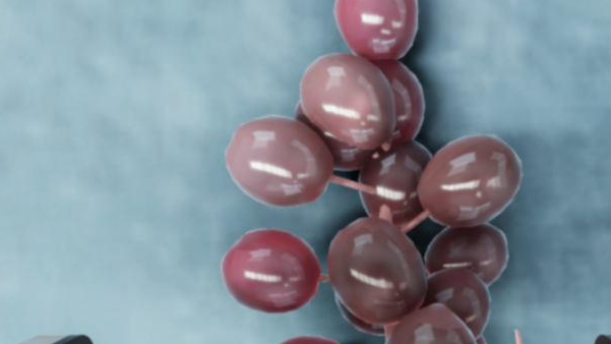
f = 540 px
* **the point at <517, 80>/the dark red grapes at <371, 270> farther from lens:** the point at <517, 80>
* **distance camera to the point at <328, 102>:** 11 cm
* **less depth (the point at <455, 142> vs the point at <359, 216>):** the point at <455, 142>
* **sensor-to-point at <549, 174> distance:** 13 cm
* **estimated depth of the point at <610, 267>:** 13 cm
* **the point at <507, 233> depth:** 13 cm
